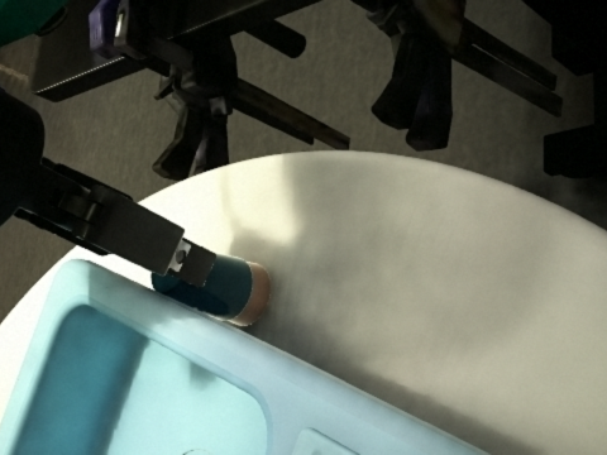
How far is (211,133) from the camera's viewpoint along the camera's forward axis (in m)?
0.81

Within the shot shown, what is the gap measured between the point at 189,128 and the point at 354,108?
1.37m

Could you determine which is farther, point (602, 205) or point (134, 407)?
point (602, 205)

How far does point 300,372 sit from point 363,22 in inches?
72.59

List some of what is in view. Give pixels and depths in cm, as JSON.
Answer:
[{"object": "tumbler", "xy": [252, 315], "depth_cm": 58.6}]

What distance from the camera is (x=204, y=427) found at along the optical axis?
53.9 cm

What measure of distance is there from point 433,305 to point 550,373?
79mm

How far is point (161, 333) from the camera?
492 mm

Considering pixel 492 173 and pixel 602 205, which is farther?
pixel 492 173

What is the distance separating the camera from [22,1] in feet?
1.32

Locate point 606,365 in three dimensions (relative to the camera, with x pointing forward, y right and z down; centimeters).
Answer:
(42.9, 13.7, 6.3)

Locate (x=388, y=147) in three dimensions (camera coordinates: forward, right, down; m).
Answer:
(2.019, 0.183, -0.172)

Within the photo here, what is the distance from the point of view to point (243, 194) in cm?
63.3

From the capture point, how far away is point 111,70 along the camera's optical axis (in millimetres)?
824

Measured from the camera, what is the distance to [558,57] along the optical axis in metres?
1.55

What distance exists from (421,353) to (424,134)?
193mm

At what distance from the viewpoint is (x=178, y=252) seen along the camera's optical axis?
19.78 inches

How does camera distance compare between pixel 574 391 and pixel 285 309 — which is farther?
pixel 285 309
